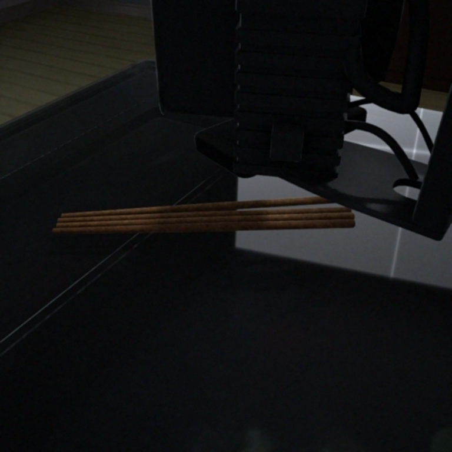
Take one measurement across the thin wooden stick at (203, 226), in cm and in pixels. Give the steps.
Real span ≈ 23.8 cm
Opposite edges: (52, 231), (355, 223)
Span in pixels = sqrt((355 - 52)^2 + (231 - 223)^2) = 303 px
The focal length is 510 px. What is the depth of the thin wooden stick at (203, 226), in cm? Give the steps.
Depth = focal length * real span / span in pixels = 510 * 23.8 / 303 = 40.1 cm
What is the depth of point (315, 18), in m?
0.169
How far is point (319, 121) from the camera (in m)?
0.191
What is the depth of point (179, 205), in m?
0.428
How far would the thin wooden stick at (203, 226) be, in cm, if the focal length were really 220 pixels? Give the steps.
Depth = focal length * real span / span in pixels = 220 * 23.8 / 303 = 17.3 cm
